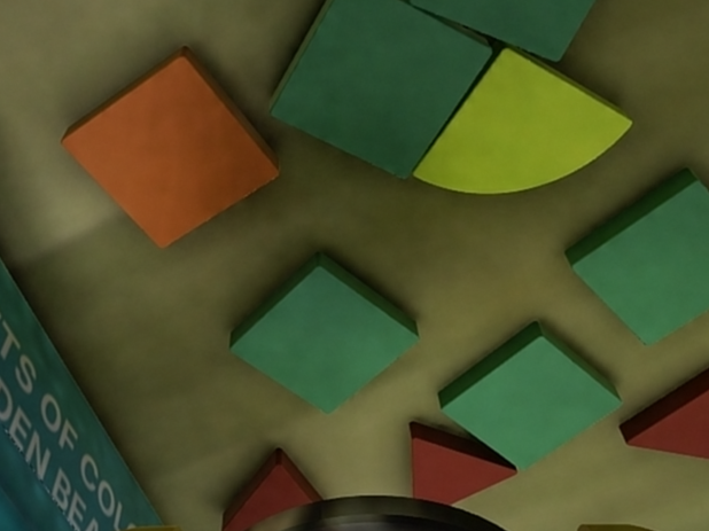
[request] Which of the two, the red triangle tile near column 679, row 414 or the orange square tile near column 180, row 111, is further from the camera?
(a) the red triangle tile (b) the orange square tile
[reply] (a)
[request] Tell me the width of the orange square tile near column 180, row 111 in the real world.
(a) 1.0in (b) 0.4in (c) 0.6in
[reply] (a)
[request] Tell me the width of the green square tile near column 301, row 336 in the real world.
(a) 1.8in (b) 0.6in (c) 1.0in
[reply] (c)
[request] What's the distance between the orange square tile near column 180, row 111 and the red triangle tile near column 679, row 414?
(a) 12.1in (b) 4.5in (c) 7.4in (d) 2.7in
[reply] (b)
